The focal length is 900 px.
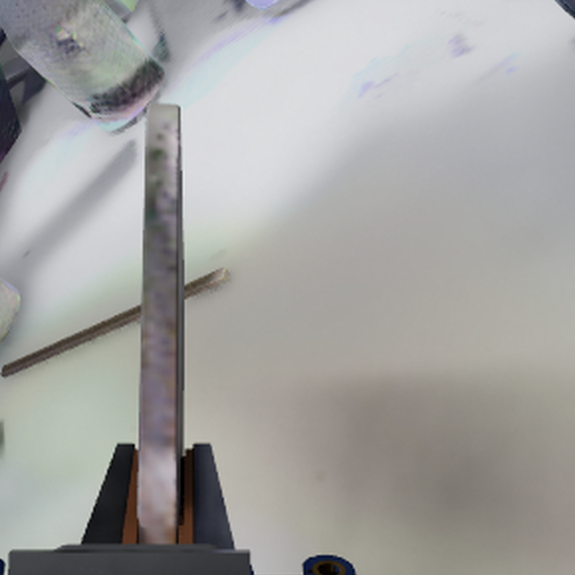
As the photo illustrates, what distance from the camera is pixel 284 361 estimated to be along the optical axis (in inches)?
18.39

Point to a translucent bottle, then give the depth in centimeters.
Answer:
(58, 22), 71.0 centimeters

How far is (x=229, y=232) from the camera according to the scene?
1.886 ft

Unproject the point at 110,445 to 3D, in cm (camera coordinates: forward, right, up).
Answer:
(51.6, -10.4, -9.2)

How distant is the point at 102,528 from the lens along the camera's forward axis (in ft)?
0.593

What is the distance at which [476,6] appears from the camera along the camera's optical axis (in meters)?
0.555

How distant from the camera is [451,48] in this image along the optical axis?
545mm

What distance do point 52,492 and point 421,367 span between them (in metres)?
0.245

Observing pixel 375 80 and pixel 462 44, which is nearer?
pixel 462 44

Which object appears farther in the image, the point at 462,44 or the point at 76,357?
the point at 76,357

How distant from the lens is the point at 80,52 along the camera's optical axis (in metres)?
0.727

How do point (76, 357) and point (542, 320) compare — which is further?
point (76, 357)

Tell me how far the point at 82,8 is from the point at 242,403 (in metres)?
0.408

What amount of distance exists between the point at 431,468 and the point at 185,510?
0.657ft

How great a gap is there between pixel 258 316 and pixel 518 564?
218mm

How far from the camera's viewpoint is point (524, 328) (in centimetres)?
38.8

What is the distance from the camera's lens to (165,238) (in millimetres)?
207

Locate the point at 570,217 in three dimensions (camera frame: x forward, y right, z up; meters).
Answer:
(0.410, 0.123, 0.031)
